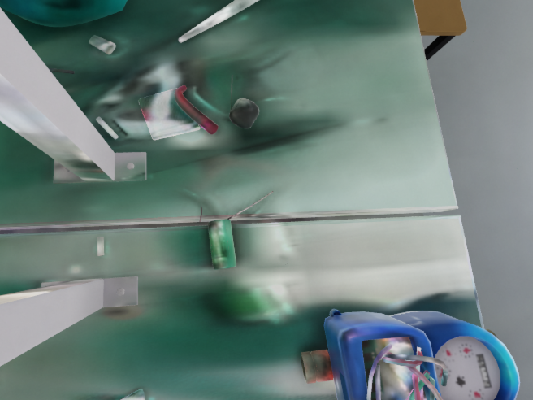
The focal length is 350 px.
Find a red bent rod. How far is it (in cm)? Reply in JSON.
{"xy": [205, 120], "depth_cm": 41.6}
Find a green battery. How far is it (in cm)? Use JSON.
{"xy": [223, 230], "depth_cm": 37.4}
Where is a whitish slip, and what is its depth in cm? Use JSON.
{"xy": [174, 121], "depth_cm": 42.4}
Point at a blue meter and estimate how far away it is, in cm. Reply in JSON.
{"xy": [387, 364], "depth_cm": 28.2}
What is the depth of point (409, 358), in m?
0.263
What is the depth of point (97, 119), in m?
0.412
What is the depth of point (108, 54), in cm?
43.5
